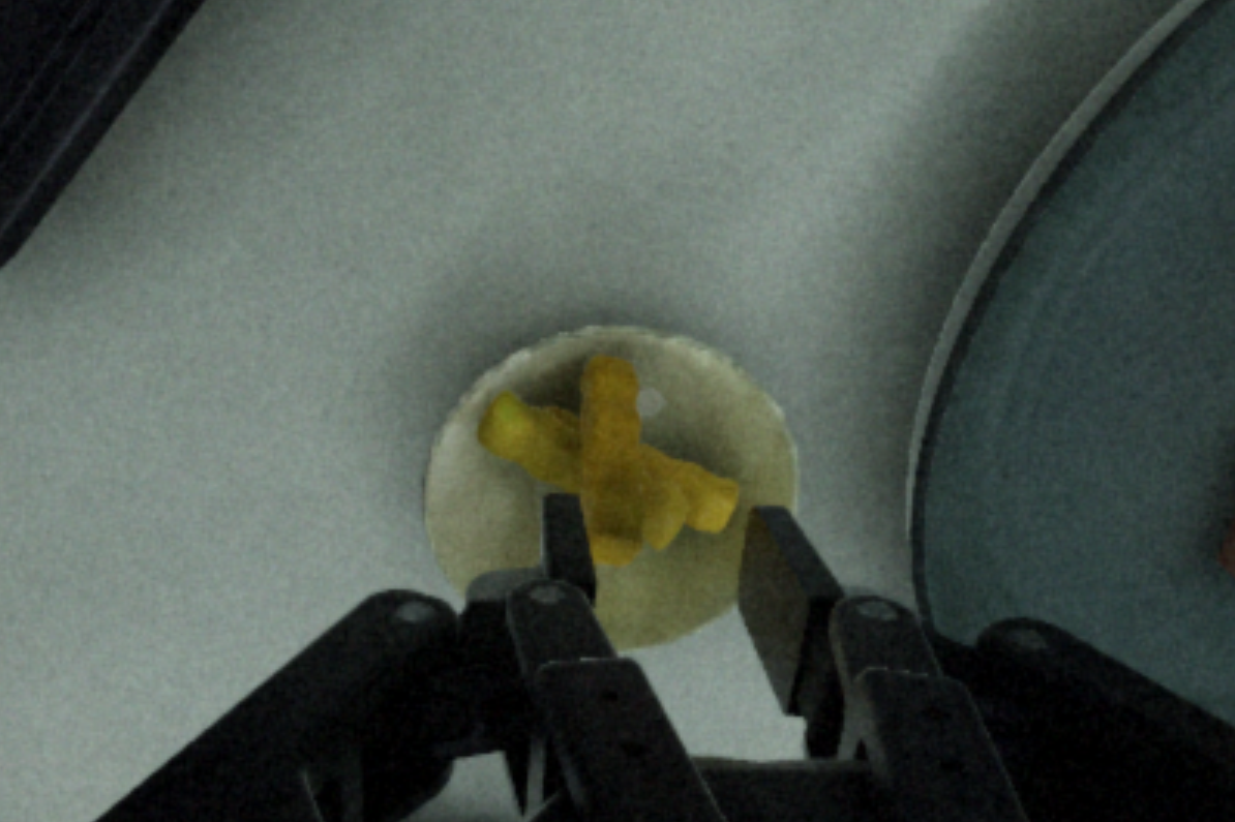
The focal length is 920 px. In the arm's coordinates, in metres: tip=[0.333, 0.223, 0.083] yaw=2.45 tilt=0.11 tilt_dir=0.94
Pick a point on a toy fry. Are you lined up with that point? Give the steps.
Toy fry: pixel (625, 500)
Spot straight below the gripper: (641, 477)
Error right in the picture ≈ -0.004 m
Error up in the picture ≈ -0.001 m
Picture right, in the arm's axes = (cos(yaw), sin(yaw)) = (cos(2.45), sin(2.45)) = (-0.770, 0.638)
Picture up, in the arm's axes = (-sin(yaw), cos(yaw)) = (-0.638, -0.770)
Move = error right × picture right + error up × picture up = -0.004 × (-0.770, 0.638) + (-0.001) × (-0.638, -0.770) = (0.004, -0.002) m
Target = tip + move = (0.333, 0.223) + (0.004, -0.002) = (0.337, 0.221) m
Length of the move = √(0.004² + (-0.002)²) = 0.004 m
Lined up (within 0.02 m)? 0.004 < 0.02, so yes
